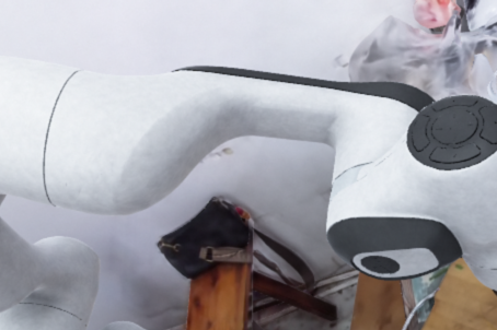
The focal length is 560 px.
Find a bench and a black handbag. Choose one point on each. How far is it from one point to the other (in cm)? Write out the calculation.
Bench: at (234, 278), depth ≈ 153.5 cm
Black handbag: at (195, 246), depth ≈ 157.5 cm
Gap in the image plane ≈ 14.5 cm
Depth gap = 157.5 - 153.5 = 4.0 cm
Distance = sqrt(gap in the image plane^2 + depth gap^2) = sqrt(14.5^2 + 4.0^2) = 15.0 cm
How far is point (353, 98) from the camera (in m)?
0.495
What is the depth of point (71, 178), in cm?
40.5
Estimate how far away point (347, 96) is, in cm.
49.7
